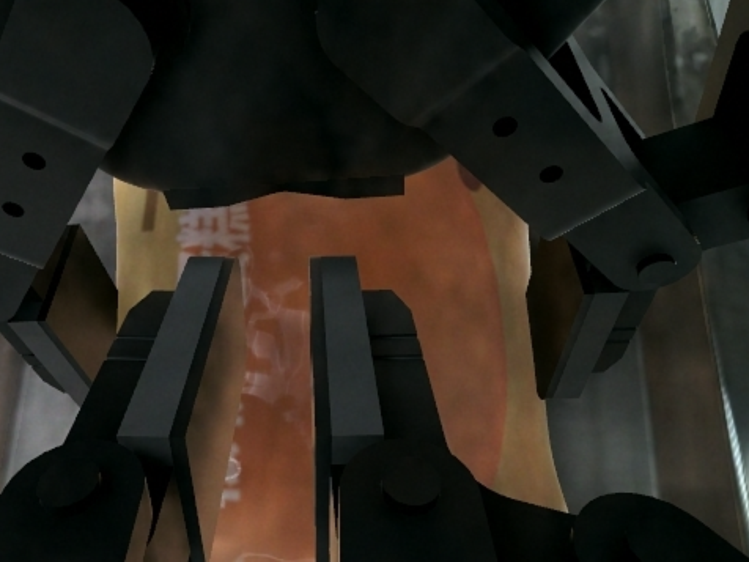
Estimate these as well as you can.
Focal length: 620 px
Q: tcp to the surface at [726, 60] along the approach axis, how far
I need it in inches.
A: Approximately 0.6in.
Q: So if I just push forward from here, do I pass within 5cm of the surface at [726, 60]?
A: No.
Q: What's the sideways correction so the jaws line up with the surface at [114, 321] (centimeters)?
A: Left by 3.6cm.
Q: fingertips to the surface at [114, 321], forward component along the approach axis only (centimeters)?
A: Approximately 3.1cm.
